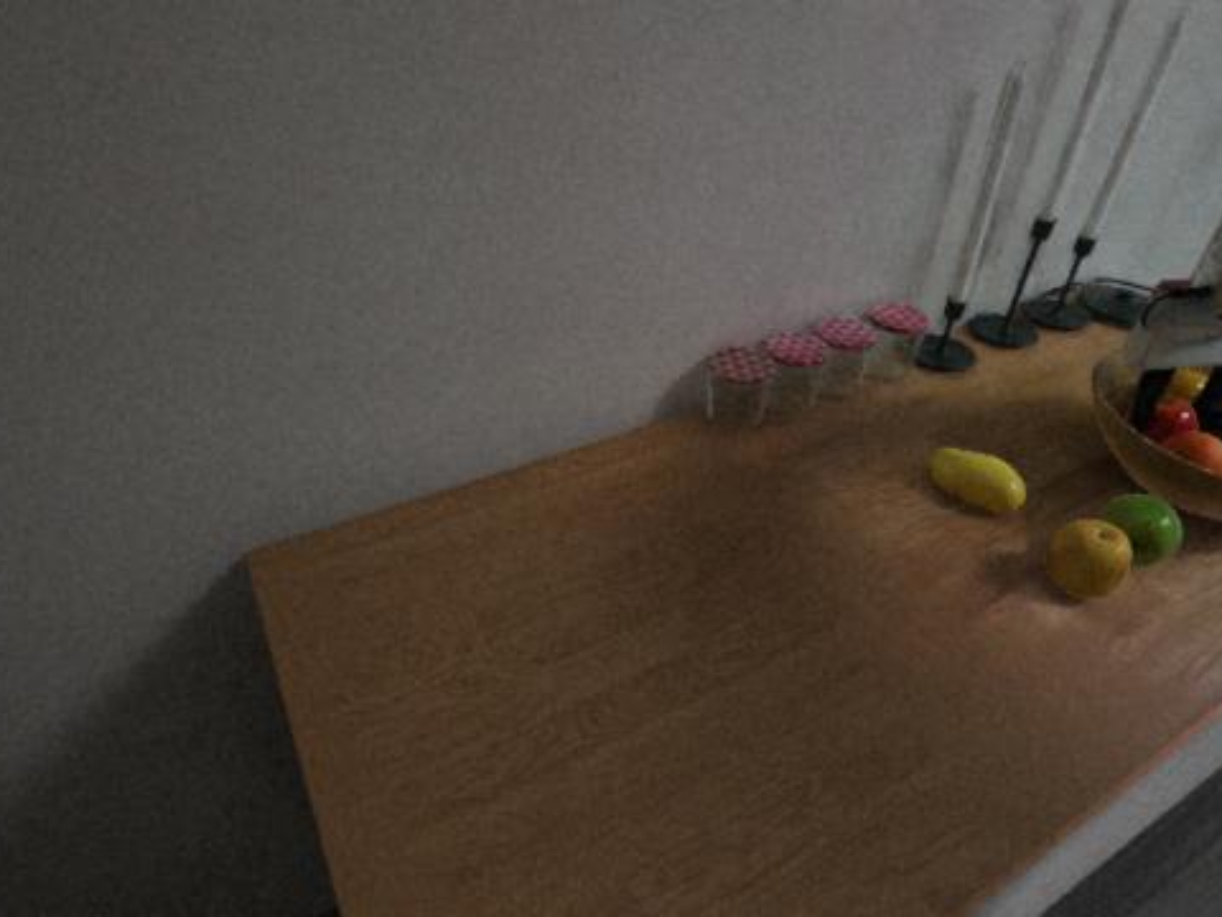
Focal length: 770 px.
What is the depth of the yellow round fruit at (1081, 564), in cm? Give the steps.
Real size ≈ 8.4 cm
Endpoints: (1059, 588), (1117, 529)
Size in the image = sqrt((1117 - 1059)^2 + (588 - 529)^2) = 83 px
Depth = focal length * real size / size in the image = 770 * 8.4 / 83 = 77.9 cm
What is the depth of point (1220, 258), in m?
0.85
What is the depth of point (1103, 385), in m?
1.01
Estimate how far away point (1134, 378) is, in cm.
105.0
